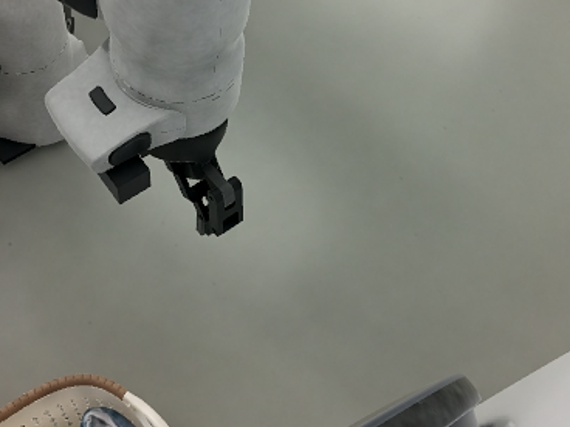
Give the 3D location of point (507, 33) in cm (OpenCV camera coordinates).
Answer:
(34.0, -27.6, 121.0)

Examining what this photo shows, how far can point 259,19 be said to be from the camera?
3.826 ft

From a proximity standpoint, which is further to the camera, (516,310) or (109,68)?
(516,310)

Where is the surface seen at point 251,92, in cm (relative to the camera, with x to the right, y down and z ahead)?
(-4.7, -17.0, 111.2)

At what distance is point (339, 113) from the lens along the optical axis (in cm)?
111.4

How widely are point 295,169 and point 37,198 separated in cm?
33.1

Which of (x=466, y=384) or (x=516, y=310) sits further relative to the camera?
(x=516, y=310)

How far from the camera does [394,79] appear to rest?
1.149m

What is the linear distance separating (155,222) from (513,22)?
2.077 feet

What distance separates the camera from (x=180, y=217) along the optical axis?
3.349ft

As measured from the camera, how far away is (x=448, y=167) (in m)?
1.097

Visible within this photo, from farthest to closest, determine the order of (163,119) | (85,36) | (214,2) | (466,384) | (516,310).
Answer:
(85,36), (516,310), (163,119), (214,2), (466,384)

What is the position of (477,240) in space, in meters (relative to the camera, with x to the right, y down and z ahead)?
(0.252, 0.035, 1.056)

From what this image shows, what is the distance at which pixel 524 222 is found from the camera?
1.076 meters

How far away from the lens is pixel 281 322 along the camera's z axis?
97.9 cm

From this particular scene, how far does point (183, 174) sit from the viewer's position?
62.2 cm

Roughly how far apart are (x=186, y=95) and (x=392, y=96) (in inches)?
26.81

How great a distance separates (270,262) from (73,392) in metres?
0.309

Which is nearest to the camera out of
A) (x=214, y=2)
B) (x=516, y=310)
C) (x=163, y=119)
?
(x=214, y=2)

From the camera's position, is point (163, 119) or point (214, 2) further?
point (163, 119)

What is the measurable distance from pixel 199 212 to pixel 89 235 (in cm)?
38.9

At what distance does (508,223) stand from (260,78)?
0.393m

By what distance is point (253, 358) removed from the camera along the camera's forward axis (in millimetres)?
958
